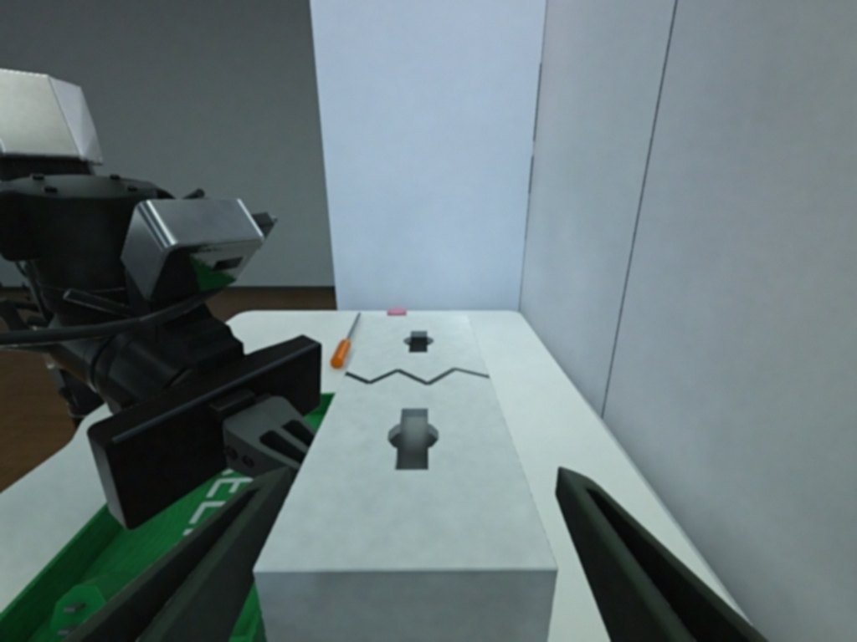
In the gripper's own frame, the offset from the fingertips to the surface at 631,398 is 20 centimeters to the right, 10 centimeters down and 25 centimeters forward.
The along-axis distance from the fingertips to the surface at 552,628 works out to 9 centimeters.
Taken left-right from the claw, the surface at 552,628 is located 8 centimeters to the right.
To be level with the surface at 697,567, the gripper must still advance 12 centimeters.
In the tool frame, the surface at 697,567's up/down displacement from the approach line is 16 centimeters down.
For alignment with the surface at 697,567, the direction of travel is right.
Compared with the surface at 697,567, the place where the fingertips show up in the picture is higher.
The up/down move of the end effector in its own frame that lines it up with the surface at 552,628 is 17 centimeters down.
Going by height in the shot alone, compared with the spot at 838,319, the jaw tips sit lower.
